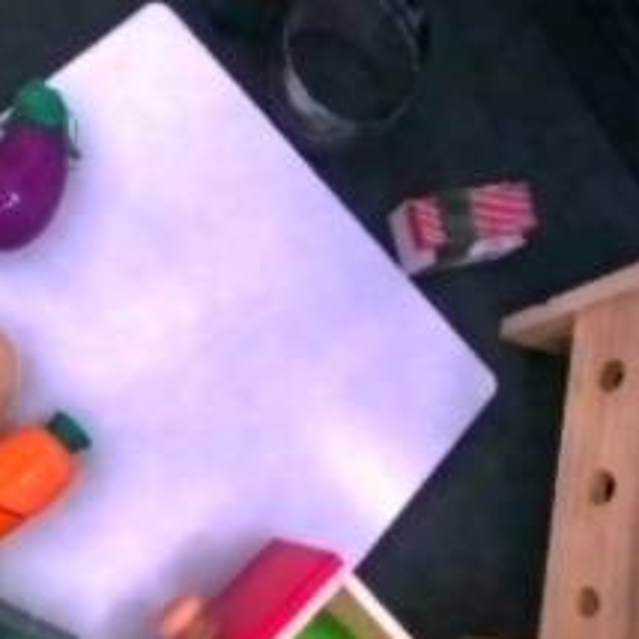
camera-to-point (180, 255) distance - 31.4 cm
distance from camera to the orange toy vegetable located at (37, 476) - 23.4 cm
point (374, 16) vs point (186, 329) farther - point (374, 16)
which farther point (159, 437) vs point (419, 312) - point (419, 312)
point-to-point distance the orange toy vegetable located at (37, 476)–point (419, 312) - 22.0 cm
